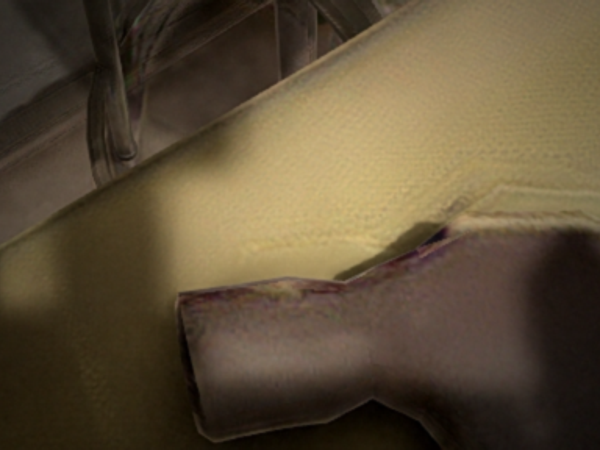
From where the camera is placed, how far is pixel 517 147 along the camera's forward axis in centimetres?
18.3

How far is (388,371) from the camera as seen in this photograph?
0.473 feet

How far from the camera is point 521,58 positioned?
0.190m

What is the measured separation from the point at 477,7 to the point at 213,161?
0.206ft

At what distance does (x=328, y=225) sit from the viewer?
0.178m

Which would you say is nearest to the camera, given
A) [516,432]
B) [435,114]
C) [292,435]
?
[516,432]

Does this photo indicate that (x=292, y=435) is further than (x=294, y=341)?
Yes

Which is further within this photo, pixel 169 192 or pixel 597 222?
pixel 169 192

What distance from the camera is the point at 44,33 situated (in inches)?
35.50

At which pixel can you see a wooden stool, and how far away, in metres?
(100, 25), 0.728 metres

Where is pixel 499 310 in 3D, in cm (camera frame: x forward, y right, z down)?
(14.0, 3.0, 1.3)

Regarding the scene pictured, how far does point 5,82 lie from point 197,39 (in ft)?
0.670

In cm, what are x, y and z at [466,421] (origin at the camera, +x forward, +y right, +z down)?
(13.8, 2.4, 2.9)

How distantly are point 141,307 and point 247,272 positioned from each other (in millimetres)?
20

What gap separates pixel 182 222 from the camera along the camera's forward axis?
0.177 m

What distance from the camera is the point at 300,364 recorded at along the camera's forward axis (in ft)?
0.467

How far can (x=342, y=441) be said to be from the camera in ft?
0.534

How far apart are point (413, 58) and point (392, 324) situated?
0.218 ft
